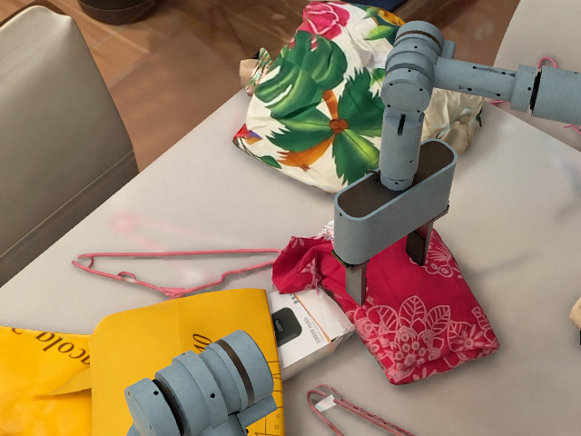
[INFO] the white power bank box at <300, 326> depth from viewpoint: 1.4 m
[INFO] sensor-to-dusty pink hanger at <379, 423> distance: 1.4 m
[INFO] pixel <285, 262> / pixel <525, 215> distance: 0.4 m
[INFO] distance between pixel <355, 262> and the dusty pink hanger at <379, 423>: 0.2 m
[INFO] pixel <285, 262> observed depth: 1.5 m
[INFO] pixel <254, 72> vs pixel <355, 262> farther: pixel <254, 72>
[INFO] distance from camera to pixel <525, 215>: 1.6 m
[INFO] pixel <493, 242> distance to camera: 1.5 m
